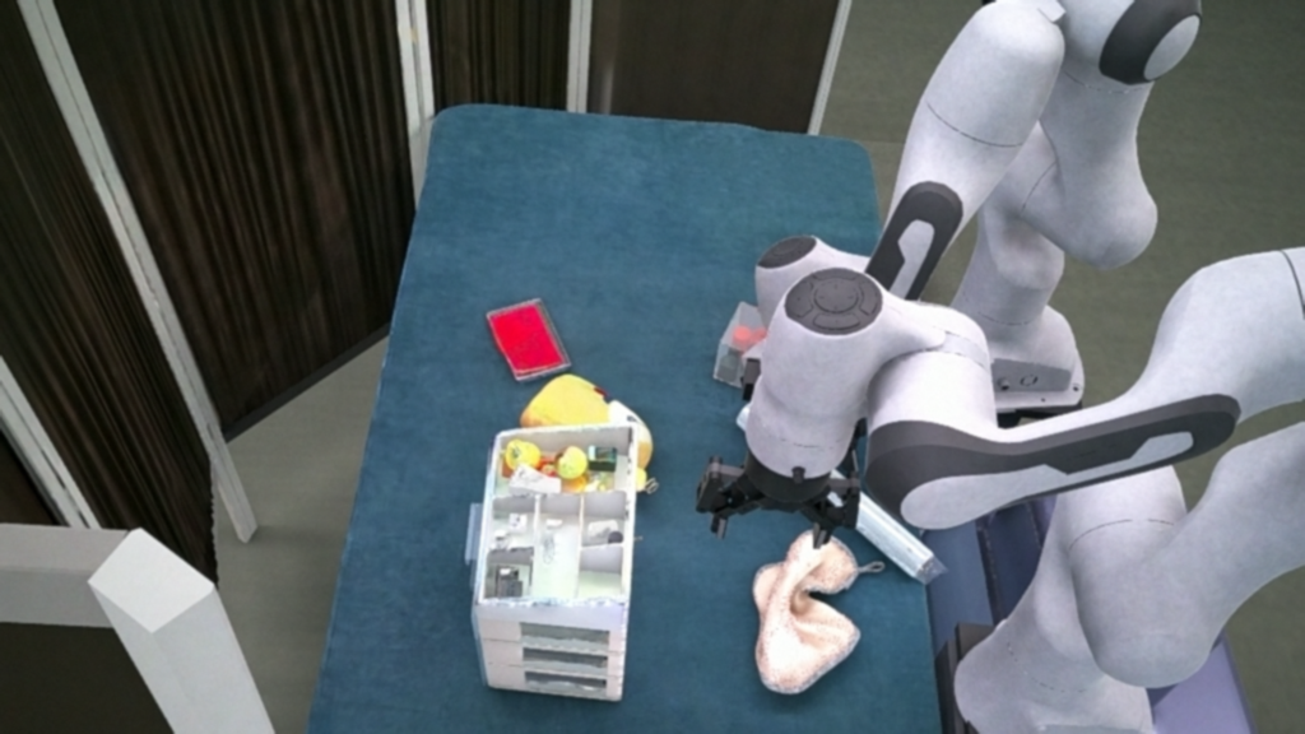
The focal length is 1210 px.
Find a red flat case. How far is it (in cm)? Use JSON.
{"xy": [532, 324], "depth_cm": 167.0}
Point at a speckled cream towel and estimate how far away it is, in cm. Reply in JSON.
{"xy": [790, 580], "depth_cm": 139.2}
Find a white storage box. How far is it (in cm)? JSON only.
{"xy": [540, 641], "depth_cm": 124.4}
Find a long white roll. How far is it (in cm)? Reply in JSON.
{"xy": [892, 540], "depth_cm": 147.8}
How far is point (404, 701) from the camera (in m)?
1.335
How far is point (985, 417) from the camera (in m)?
0.885
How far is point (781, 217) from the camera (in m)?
1.861
